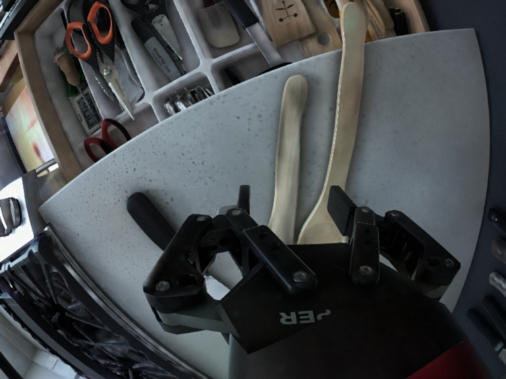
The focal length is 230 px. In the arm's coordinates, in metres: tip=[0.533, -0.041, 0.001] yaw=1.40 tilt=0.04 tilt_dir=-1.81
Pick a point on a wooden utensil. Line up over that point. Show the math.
Wooden utensil: at (295, 108)
Spot straight below the gripper: (283, 173)
Offset right in the picture ≈ 0.008 m
Offset up in the picture ≈ 0.061 m
Picture right, in the arm's axes = (cos(yaw), sin(yaw)) = (cos(1.40), sin(1.40)) = (0.170, 0.985)
Picture up, in the arm's axes = (-sin(yaw), cos(yaw)) = (-0.985, 0.170)
Move = offset right × picture right + offset up × picture up = 0.008 × (0.170, 0.985) + 0.061 × (-0.985, 0.170) = (-0.059, 0.018) m
New position = tip + move = (0.533, -0.041) + (-0.059, 0.018) = (0.474, -0.023) m
Distance to move = √((-0.059)² + 0.018²) = 0.062 m
Lined up to begin with (within 0.02 m)? 0.062 ≥ 0.02, so no
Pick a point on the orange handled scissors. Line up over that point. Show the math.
Orange handled scissors: at (107, 71)
Spot straight below the gripper: (283, 173)
Offset right in the picture ≈ -0.247 m
Offset up in the picture ≈ 0.126 m
Picture right, in the arm's axes = (cos(yaw), sin(yaw)) = (cos(1.40), sin(1.40)) = (0.170, 0.985)
Picture up, in the arm's axes = (-sin(yaw), cos(yaw)) = (-0.985, 0.170)
Move = offset right × picture right + offset up × picture up = -0.247 × (0.170, 0.985) + 0.126 × (-0.985, 0.170) = (-0.166, -0.222) m
New position = tip + move = (0.533, -0.041) + (-0.166, -0.222) = (0.367, -0.263) m
Distance to move = √((-0.166)² + (-0.222)²) = 0.277 m
Lined up to begin with (within 0.02 m)? 0.277 ≥ 0.02, so no
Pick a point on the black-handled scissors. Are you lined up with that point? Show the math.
Black-handled scissors: at (162, 20)
Spot straight below the gripper: (283, 173)
Offset right in the picture ≈ -0.170 m
Offset up in the picture ≈ 0.199 m
Picture right, in the arm's axes = (cos(yaw), sin(yaw)) = (cos(1.40), sin(1.40)) = (0.170, 0.985)
Picture up, in the arm's axes = (-sin(yaw), cos(yaw)) = (-0.985, 0.170)
Move = offset right × picture right + offset up × picture up = -0.170 × (0.170, 0.985) + 0.199 × (-0.985, 0.170) = (-0.225, -0.134) m
New position = tip + move = (0.533, -0.041) + (-0.225, -0.134) = (0.308, -0.175) m
Distance to move = √((-0.225)² + (-0.134)²) = 0.262 m
Lined up (within 0.02 m)? 0.262 ≥ 0.02, so no
